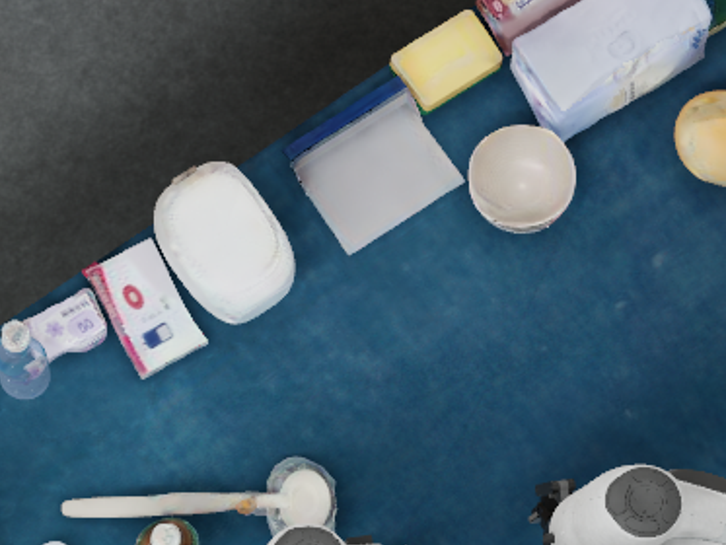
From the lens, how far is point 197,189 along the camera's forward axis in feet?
12.078

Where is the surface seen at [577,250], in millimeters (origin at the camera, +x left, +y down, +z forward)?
(-236, -25, 3813)

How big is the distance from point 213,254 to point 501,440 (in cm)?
38.0

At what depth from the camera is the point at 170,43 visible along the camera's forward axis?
4.644 meters

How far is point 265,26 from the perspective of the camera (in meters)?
4.658

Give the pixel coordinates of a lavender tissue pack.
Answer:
[590,55]

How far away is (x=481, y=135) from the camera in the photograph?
384.1 centimetres

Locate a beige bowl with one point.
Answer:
(508, 170)

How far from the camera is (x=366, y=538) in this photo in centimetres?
341.4

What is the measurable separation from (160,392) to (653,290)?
553 millimetres

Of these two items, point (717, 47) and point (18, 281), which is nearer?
point (717, 47)

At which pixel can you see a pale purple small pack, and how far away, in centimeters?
(82, 320), 373.1 centimeters

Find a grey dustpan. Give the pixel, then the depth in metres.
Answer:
(386, 181), 3.819 metres

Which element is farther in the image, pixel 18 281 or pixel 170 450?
pixel 18 281

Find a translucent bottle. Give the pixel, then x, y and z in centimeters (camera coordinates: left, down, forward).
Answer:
(24, 370), at (35.2, 10.2, 359.1)

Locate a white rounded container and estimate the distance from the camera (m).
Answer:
(215, 259), 3.661 m

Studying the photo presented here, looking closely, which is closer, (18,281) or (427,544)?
(427,544)

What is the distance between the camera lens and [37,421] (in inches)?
146.92

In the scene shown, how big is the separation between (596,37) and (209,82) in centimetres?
96.8

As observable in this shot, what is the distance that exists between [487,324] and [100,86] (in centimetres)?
101.6

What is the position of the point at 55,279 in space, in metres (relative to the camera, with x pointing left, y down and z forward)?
(0.405, 0.009, 4.552)

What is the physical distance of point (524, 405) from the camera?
376.4 centimetres

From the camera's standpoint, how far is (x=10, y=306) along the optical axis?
4539 millimetres
